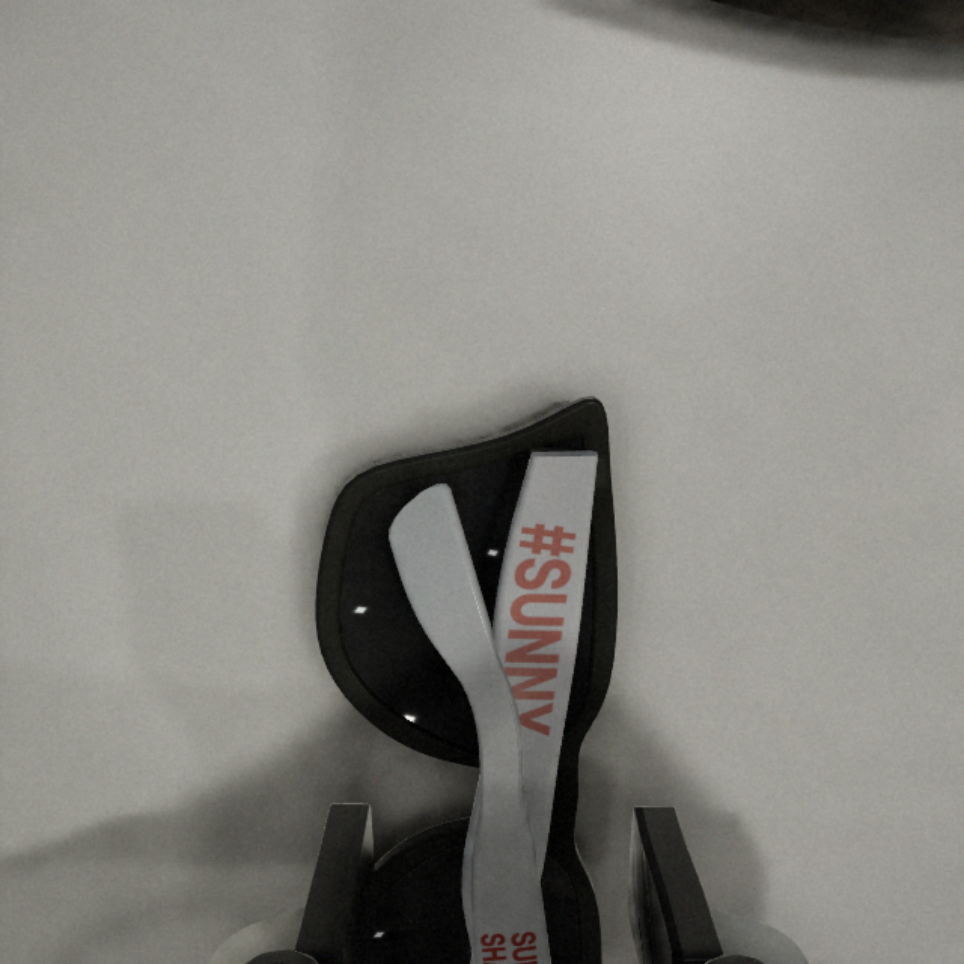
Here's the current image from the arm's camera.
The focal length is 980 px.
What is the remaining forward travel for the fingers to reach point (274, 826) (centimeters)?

about 0.8 cm

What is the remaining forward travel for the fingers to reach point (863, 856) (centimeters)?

about 1.0 cm

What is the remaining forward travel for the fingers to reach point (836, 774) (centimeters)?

about 0.9 cm

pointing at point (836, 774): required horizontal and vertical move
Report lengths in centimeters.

right: 6.0 cm, up: 0.9 cm

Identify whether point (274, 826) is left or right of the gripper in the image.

left

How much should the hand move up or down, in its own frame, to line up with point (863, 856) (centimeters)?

down: 0.8 cm

